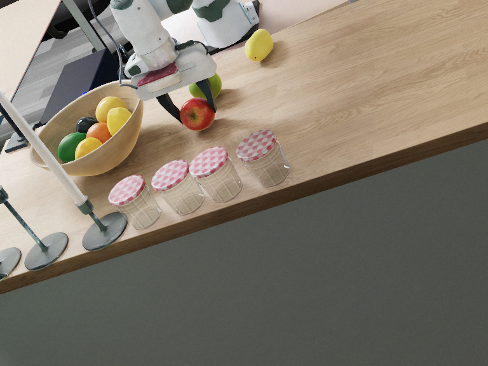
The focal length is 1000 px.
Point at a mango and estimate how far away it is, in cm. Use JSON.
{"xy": [252, 46], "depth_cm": 244.7}
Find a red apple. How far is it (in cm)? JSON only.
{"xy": [192, 110], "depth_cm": 232.3}
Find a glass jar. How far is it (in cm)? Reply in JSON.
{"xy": [269, 167], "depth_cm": 201.4}
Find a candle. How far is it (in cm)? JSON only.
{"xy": [28, 131], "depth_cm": 206.4}
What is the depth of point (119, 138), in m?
2.32
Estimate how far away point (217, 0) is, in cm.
289.1
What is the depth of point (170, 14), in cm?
227.3
